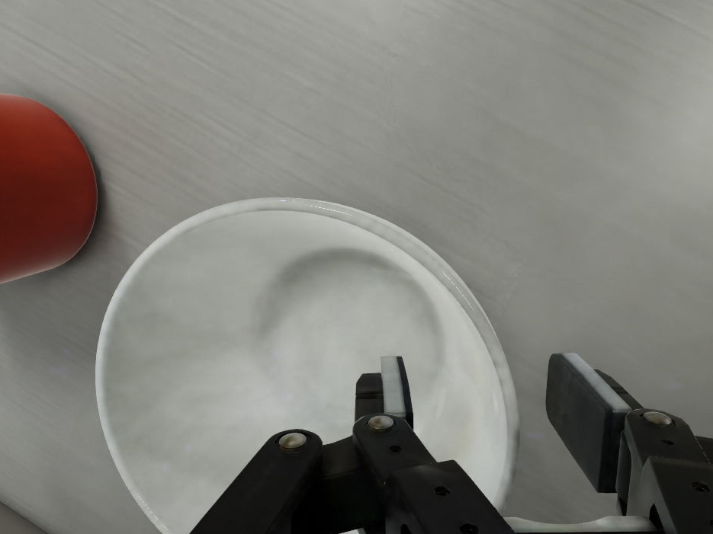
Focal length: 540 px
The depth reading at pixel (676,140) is 7.3 inches.
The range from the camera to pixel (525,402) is 8.6 inches.
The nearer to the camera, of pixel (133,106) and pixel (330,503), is pixel (330,503).
